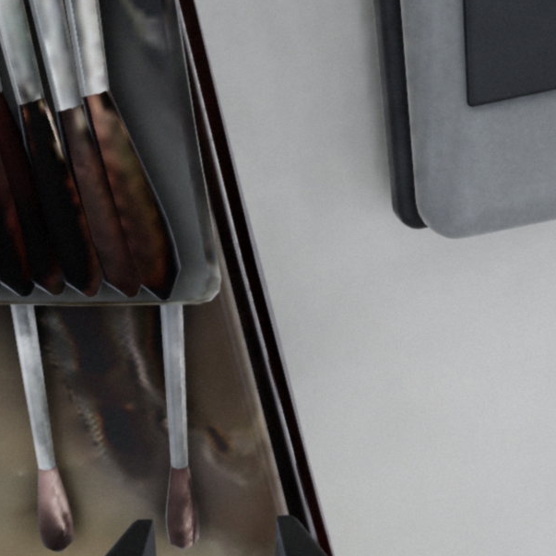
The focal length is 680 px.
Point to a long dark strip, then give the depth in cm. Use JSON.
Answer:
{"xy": [219, 142], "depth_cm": 13.8}

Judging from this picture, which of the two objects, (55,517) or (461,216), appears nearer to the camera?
(55,517)

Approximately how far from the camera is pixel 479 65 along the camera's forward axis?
0.624 metres

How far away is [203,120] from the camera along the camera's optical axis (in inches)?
4.77

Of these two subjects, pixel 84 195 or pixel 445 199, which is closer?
pixel 84 195

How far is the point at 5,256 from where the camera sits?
0.078 meters

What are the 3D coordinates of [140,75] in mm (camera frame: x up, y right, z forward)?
(23, -15, 77)

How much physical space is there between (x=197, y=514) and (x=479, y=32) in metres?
0.582

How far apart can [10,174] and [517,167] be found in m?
0.653

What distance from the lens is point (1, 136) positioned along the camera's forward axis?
0.075 meters

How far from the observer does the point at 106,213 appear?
77mm

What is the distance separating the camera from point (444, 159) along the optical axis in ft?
2.184

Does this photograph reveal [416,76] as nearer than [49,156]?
No

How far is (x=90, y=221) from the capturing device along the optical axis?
3.07 inches

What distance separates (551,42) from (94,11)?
24.99 inches

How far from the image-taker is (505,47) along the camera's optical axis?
621mm

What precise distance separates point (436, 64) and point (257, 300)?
542 millimetres

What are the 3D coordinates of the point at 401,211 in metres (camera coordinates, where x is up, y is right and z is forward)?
(0.073, 0.138, 0.778)
